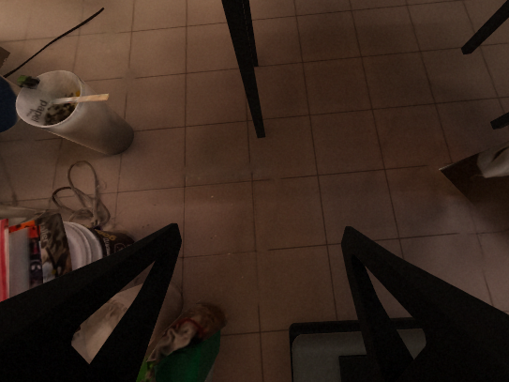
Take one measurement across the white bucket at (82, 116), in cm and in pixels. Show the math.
True size ~ 21.9 cm
Edge pixels: (64, 137), (85, 83)
Apparent size = sqrt((85 - 64)**2 + (137 - 83)**2) = 58 px
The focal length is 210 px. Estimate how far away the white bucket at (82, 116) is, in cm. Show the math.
Depth = focal length * true size / apparent size = 210 * 21.9 / 58 = 79.3 cm
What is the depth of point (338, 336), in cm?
67.5
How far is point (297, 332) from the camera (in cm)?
73.0
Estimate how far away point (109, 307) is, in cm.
64.2
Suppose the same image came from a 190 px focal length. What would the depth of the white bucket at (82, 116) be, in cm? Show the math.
Depth = focal length * true size / apparent size = 190 * 21.9 / 58 = 71.7 cm
